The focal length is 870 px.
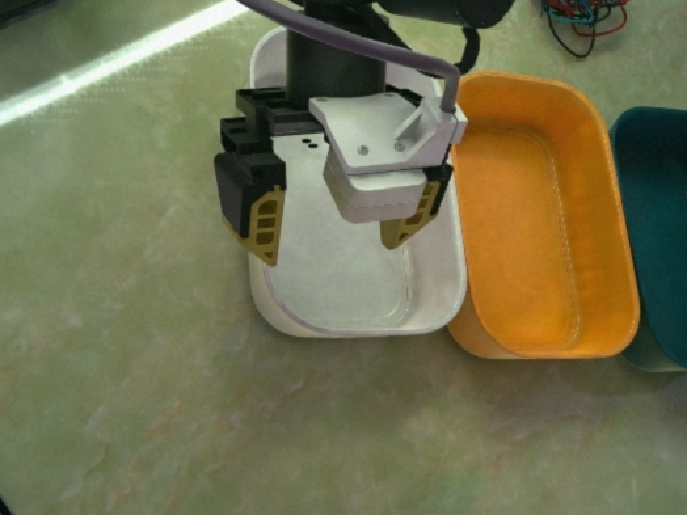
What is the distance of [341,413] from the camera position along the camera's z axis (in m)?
0.667

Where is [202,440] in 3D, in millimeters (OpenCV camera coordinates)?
(-100, 130, 617)

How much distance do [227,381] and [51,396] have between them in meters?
0.123

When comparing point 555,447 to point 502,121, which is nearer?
point 555,447

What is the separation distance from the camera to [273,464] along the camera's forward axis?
634 mm

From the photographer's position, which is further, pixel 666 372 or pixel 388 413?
pixel 666 372

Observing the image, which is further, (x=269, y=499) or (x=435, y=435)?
(x=435, y=435)

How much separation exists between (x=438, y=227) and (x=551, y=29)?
0.958 feet

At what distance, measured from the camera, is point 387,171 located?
1.416 ft

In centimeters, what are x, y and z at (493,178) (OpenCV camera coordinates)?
(13.5, -7.1, 78.9)

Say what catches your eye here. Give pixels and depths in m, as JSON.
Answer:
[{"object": "orange box", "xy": [561, 185], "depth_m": 0.812}]

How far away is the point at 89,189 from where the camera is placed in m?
0.637

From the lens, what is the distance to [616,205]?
2.489ft

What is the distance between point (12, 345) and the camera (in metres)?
0.583

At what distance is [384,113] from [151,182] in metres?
0.265

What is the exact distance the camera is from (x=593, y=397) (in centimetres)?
76.9

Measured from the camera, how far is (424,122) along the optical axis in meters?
0.431

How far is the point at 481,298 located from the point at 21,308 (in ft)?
1.214
